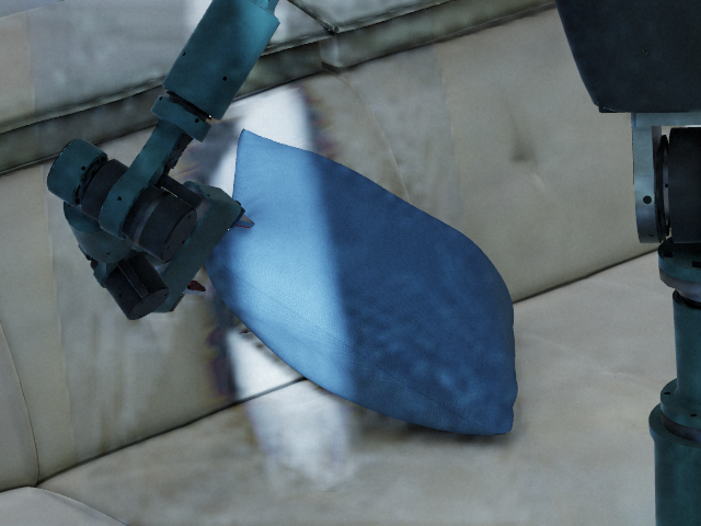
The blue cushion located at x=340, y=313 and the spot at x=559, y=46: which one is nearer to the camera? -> blue cushion located at x=340, y=313
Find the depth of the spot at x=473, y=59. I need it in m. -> 4.16
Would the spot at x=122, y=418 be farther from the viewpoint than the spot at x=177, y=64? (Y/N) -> Y
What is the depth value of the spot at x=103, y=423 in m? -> 3.76
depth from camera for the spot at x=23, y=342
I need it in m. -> 3.72
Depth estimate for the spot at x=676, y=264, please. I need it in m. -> 2.91
